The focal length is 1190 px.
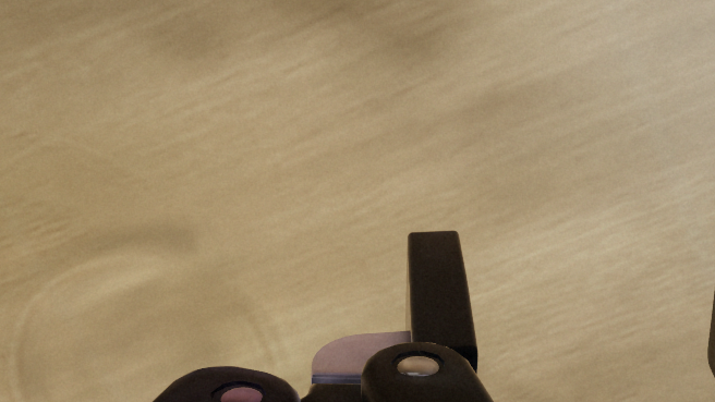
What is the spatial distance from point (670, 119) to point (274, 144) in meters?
0.088

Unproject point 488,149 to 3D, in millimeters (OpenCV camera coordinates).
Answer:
(29, -11, 266)

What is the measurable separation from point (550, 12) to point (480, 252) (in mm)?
58

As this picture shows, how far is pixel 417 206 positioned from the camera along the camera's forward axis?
0.271 m

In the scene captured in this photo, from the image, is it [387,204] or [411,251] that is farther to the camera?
[387,204]

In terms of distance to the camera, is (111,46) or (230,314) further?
(230,314)

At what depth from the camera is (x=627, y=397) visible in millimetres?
288

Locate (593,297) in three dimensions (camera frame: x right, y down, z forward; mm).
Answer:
(55, 23, 278)

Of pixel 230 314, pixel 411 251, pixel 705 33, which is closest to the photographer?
pixel 411 251

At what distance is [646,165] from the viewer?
0.266 m

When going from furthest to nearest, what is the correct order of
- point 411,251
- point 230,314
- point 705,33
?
point 230,314 → point 705,33 → point 411,251

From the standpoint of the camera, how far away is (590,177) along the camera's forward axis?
267mm

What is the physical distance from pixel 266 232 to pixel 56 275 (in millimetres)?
50

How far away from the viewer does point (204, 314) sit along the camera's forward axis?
0.282 m

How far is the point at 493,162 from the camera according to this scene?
0.875 feet

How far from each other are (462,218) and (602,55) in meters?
0.048

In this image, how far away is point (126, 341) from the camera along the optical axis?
11.23 inches

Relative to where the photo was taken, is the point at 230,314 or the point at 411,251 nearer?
the point at 411,251

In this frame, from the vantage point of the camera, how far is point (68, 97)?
0.864 feet

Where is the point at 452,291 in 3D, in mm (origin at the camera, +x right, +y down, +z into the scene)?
(12, 11, 148)

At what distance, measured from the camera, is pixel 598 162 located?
0.873 ft

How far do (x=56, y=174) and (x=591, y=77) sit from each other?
4.76 inches

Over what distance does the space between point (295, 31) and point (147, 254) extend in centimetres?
6.3
